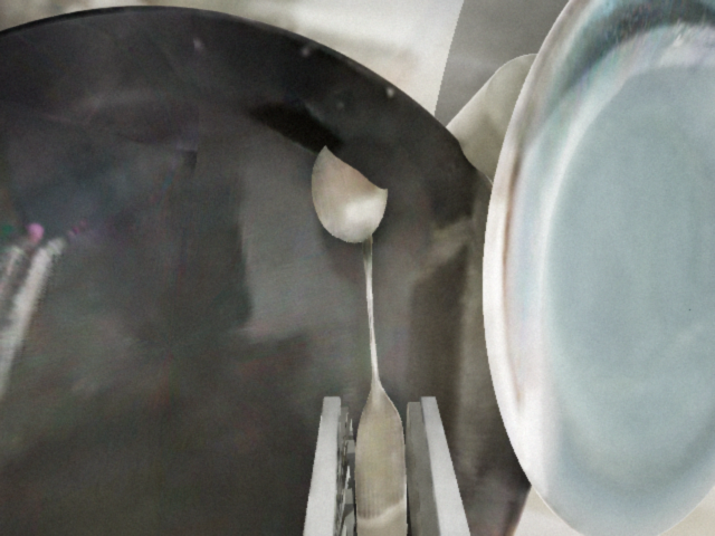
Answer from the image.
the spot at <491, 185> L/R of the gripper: right
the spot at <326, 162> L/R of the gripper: left
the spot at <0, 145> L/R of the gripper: left
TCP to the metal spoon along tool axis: 2.2 cm
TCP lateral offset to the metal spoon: right: 0.3 cm
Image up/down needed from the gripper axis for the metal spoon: down
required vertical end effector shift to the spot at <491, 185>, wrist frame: up: 3.6 cm
